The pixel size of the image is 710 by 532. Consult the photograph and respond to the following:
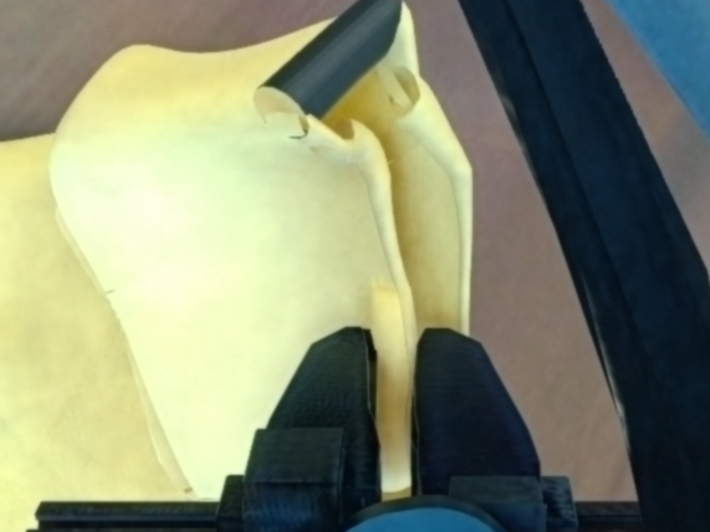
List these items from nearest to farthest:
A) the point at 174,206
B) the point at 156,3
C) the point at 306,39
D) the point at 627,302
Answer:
the point at 627,302 → the point at 306,39 → the point at 174,206 → the point at 156,3

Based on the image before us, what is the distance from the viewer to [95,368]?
0.274 m

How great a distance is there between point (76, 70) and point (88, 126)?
10.5cm

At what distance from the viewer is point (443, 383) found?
17.2cm

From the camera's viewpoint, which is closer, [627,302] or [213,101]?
[627,302]

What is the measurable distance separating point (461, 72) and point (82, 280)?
166 millimetres

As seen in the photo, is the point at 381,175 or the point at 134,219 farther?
the point at 134,219

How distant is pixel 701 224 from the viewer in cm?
45.8

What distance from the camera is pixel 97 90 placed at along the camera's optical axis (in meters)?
0.202

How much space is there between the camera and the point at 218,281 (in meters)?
0.206

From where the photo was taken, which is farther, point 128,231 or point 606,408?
point 606,408

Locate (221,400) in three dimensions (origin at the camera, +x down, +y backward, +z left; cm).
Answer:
(2.5, -21.0, 2.5)

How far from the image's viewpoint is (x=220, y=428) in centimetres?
21.2

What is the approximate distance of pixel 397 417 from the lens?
182 mm

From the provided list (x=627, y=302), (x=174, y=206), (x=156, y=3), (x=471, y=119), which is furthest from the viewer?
(x=471, y=119)

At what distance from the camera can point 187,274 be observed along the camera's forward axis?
0.681 feet

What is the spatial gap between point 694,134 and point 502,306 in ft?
0.466

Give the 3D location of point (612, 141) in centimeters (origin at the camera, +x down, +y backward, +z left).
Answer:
(-0.6, -4.9, -1.2)

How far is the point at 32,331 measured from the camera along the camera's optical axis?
26.4cm

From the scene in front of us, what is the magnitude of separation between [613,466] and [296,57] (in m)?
0.273

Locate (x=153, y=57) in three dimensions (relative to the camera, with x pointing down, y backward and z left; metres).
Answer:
(-0.038, -0.203, 0.036)

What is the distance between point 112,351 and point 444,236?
0.375ft
